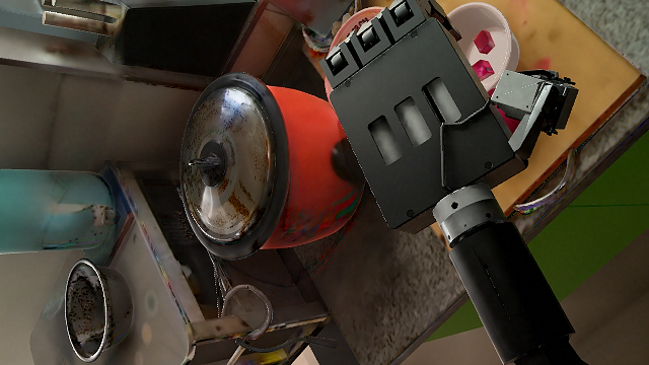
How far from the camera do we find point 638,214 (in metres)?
1.189

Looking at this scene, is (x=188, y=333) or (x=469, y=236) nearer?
(x=469, y=236)

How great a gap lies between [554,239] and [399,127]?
26.13 inches

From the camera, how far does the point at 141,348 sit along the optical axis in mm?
1002

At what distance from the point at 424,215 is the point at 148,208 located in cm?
69.9

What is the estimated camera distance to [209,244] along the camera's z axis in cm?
98.0

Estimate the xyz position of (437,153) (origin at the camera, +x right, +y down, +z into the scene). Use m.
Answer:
(0.082, -0.021, 0.448)

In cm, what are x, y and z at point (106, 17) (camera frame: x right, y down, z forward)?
(-34.5, -26.2, 97.6)

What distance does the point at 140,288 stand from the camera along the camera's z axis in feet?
3.305

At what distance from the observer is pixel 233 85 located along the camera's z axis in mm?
939

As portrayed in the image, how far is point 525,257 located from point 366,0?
696mm

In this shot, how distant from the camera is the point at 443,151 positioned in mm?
437

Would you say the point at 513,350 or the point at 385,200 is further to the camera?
the point at 385,200

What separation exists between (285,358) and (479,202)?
817 millimetres

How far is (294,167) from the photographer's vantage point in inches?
34.36

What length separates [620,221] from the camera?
115.9 centimetres

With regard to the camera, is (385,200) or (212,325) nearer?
(385,200)

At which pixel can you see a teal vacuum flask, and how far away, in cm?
(83, 217), 100.8 cm
